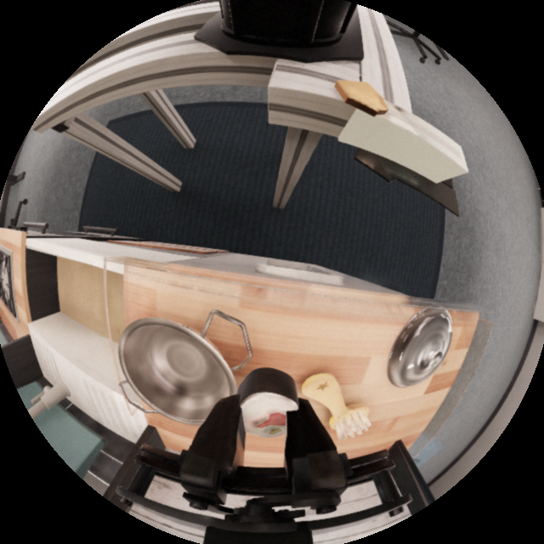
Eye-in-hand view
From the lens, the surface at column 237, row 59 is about 74 millimetres away.
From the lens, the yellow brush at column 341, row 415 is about 129 millimetres away.
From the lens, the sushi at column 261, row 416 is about 71 millimetres away.
